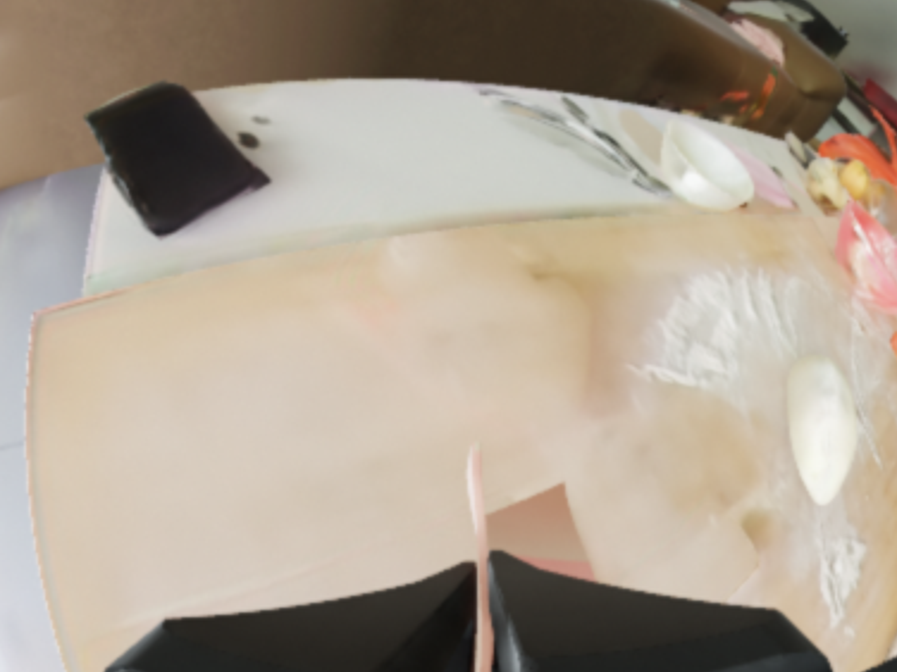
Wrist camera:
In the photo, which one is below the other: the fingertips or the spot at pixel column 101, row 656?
the spot at pixel column 101, row 656

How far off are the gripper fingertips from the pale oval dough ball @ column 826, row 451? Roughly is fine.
10 inches

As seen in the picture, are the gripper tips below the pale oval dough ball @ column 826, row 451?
yes

